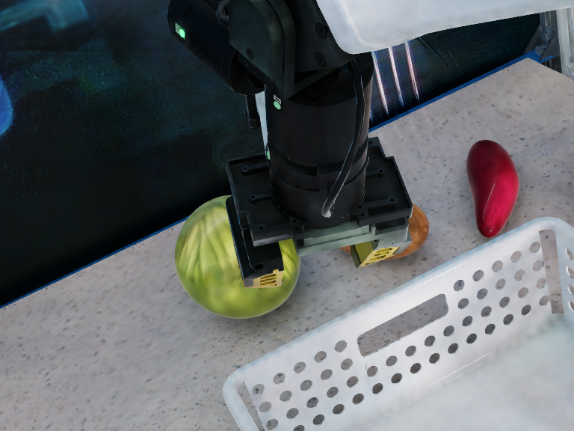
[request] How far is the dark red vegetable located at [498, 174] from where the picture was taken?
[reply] 770 mm
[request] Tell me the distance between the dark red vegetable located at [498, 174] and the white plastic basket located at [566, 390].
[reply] 212 mm
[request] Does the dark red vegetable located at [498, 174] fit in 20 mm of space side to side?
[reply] No
